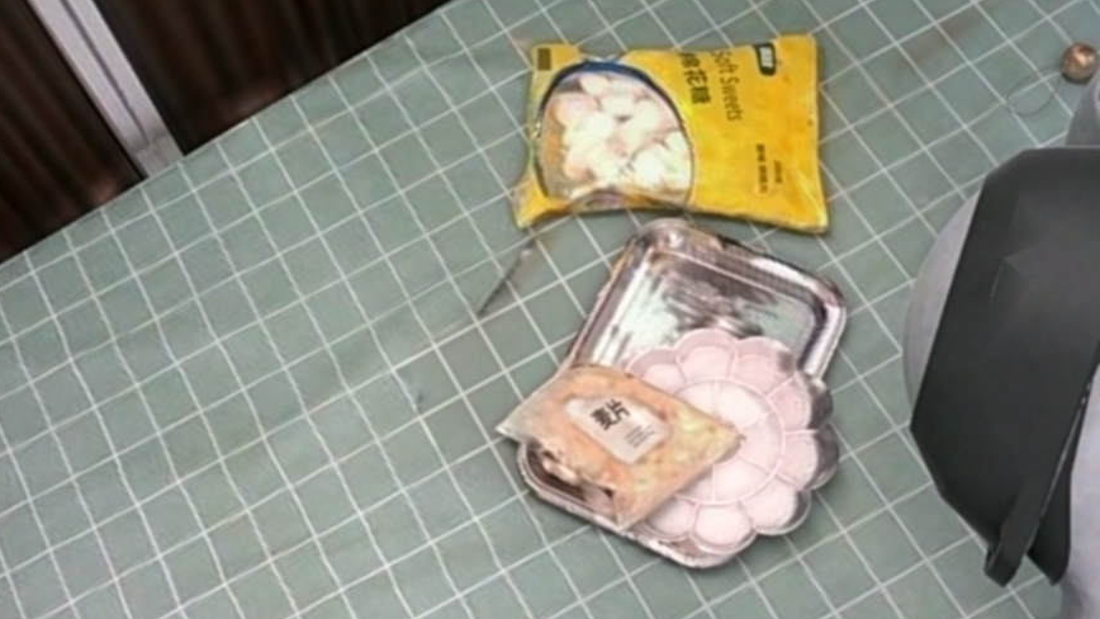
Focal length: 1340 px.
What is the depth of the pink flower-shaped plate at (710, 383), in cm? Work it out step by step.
Actual span ≈ 16.9 cm
Opposite edges: (726, 331), (742, 548)
Span in the image = √((742 - 726)² + (548 - 331)²) = 218 px
Depth = focal length · actual span / span in the image = 1340 · 16.9 / 218 = 103.9 cm
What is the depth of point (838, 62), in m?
1.112
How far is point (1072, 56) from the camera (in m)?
1.059
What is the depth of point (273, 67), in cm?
156.9
